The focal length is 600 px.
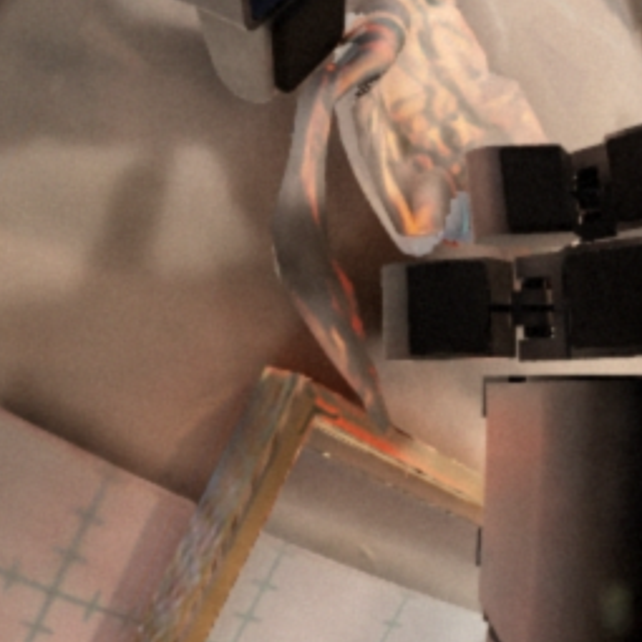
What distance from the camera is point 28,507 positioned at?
11.0cm

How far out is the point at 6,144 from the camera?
0.108m

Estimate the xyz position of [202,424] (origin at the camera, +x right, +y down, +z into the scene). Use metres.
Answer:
(-0.027, 0.024, 0.133)

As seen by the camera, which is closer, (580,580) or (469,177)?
(580,580)

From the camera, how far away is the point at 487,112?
0.164 meters

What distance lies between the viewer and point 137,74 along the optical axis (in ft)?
0.399

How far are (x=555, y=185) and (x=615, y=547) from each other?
0.118 meters

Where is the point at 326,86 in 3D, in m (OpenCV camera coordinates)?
(0.001, -0.047, 0.113)

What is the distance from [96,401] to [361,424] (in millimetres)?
58

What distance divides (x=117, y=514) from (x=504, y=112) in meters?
0.153

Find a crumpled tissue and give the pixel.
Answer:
[436,86]

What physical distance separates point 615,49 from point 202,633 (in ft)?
0.880

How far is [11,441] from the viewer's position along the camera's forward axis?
107 mm

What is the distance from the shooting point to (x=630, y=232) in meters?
0.130

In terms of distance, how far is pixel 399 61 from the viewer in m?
0.143

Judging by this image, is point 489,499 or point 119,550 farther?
point 119,550

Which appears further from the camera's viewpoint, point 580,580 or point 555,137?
point 555,137

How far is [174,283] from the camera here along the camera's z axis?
12.9 cm
